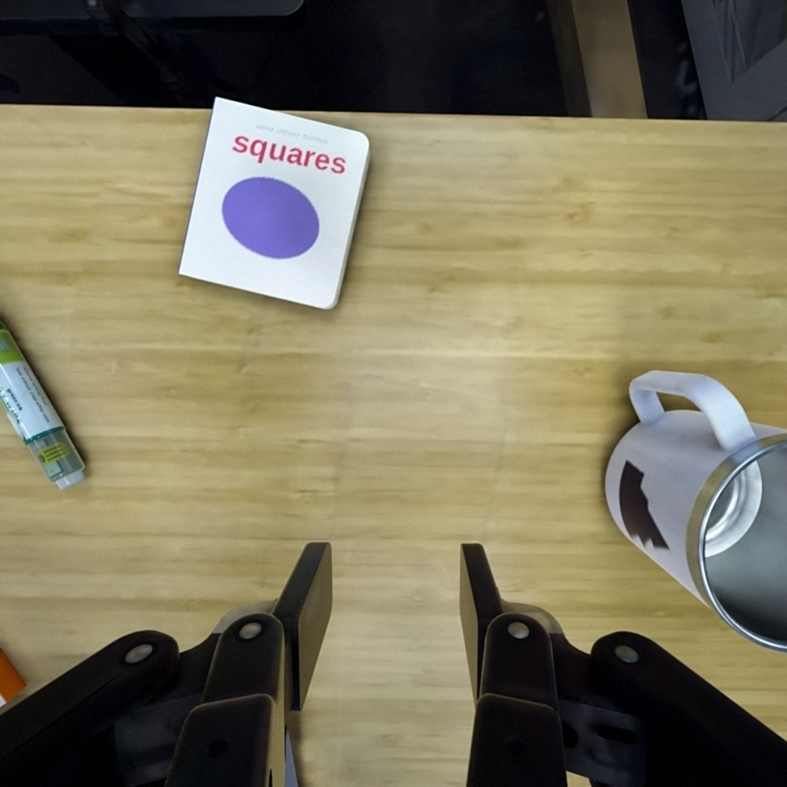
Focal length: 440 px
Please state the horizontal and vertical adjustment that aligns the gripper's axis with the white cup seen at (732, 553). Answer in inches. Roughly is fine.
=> Right by 7 inches; down by 2 inches
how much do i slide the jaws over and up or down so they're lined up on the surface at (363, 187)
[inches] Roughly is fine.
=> Left by 1 inch; up by 6 inches
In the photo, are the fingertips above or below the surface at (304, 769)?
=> Above
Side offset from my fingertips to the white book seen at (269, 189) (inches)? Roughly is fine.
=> Left by 3 inches
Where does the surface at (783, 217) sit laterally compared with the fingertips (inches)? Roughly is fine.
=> Right by 9 inches
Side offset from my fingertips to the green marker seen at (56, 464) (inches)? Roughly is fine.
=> Left by 8 inches
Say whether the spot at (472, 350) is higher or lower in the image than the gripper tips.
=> Higher
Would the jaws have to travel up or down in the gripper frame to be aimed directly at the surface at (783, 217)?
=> Up
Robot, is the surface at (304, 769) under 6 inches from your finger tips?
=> Nope
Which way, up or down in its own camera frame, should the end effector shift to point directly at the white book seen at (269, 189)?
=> Up
